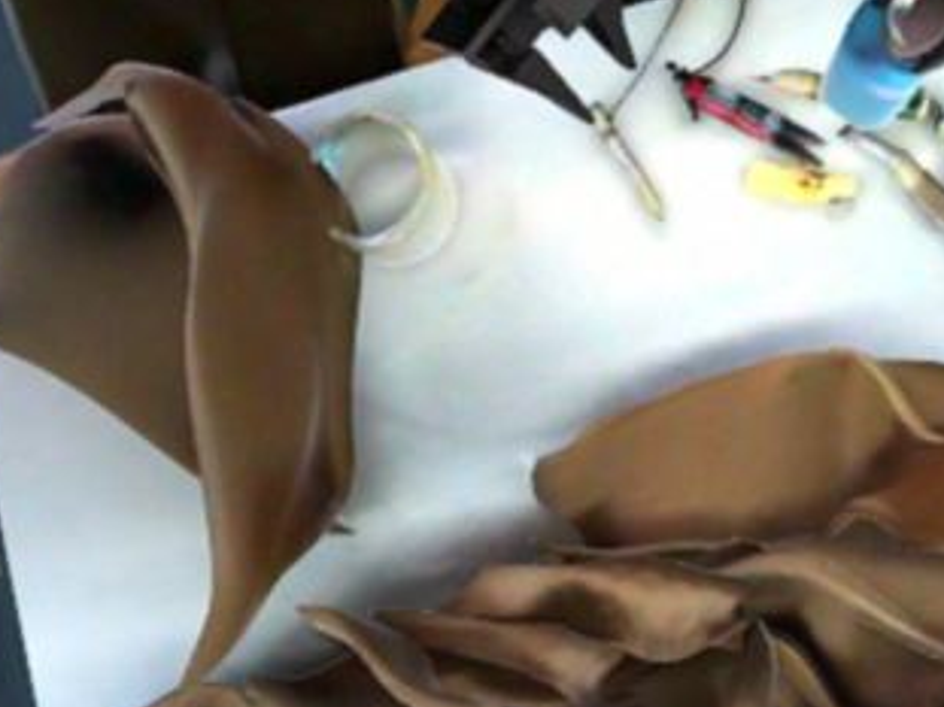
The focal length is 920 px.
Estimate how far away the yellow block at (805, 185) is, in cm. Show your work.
Physical size ≈ 7.4 cm
Edges: (746, 177), (855, 193)
Apparent size = sqrt((855 - 746)^2 + (193 - 177)^2) = 110 px
Depth = focal length * physical size / apparent size = 920 * 7.4 / 110 = 61.9 cm
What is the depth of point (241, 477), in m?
0.51
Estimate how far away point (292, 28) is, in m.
1.46
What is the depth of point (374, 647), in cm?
55.0
